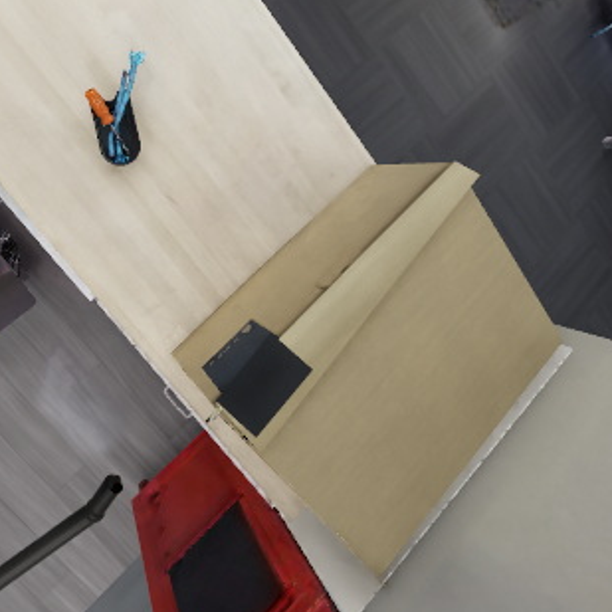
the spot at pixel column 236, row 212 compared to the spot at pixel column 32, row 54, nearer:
the spot at pixel column 32, row 54
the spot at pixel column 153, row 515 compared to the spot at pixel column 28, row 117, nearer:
the spot at pixel column 28, row 117
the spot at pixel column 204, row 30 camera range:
105.0 centimetres
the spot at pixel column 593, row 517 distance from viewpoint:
113.8 centimetres
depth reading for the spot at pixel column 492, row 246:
119.0 centimetres
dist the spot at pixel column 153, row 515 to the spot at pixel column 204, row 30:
168.4 centimetres
